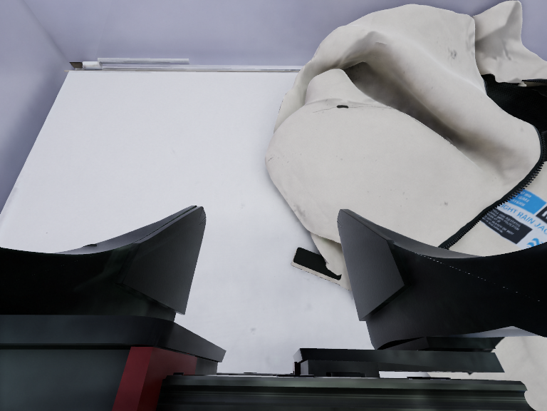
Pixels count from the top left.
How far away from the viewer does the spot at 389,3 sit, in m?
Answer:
0.394 metres
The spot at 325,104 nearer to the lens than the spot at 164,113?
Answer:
yep
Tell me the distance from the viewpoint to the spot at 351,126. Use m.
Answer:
0.299 metres
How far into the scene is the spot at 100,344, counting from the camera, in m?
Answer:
0.029 metres
